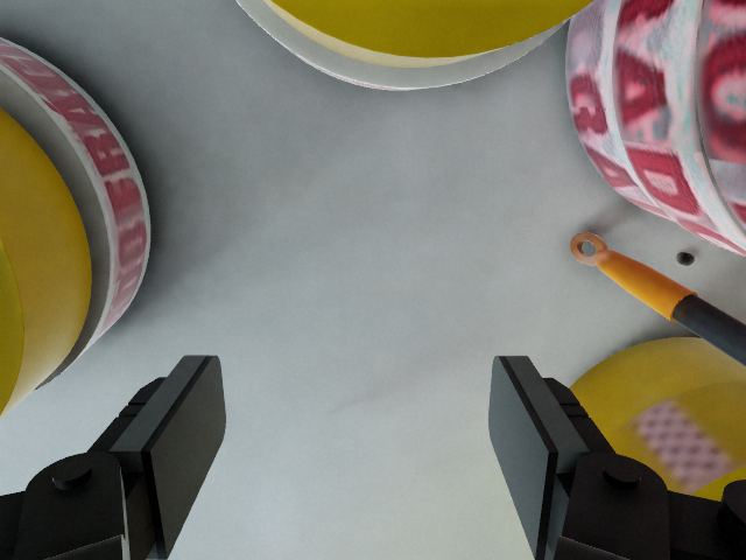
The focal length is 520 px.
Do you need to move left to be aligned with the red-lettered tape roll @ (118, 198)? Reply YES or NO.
YES
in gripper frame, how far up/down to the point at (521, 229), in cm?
1.2 cm up
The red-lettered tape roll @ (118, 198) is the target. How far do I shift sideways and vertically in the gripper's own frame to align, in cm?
9.0 cm left, 3.1 cm up
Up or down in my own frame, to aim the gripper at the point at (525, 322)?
Down
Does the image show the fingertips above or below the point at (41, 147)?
Below
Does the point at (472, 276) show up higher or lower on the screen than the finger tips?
Higher
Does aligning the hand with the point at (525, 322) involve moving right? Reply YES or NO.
YES
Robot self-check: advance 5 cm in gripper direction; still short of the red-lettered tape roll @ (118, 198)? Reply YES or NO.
YES
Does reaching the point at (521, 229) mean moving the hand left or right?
Right
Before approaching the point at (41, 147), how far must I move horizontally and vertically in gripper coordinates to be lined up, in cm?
10.5 cm left, 5.0 cm up
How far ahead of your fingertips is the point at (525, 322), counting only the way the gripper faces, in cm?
12.0 cm
